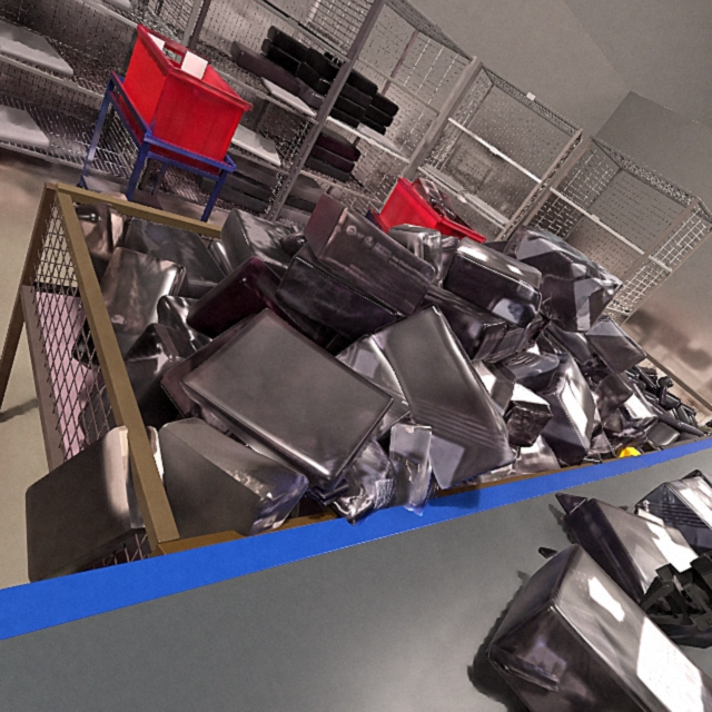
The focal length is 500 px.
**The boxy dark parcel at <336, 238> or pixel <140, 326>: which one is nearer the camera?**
The boxy dark parcel at <336, 238> is nearer the lens.

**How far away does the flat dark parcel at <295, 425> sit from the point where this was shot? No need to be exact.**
Approximately 79 cm.

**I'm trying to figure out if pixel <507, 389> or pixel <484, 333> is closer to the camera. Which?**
I'd say pixel <484, 333>.

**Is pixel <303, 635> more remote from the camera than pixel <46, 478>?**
no

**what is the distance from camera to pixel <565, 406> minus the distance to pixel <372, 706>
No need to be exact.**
91 cm behind.

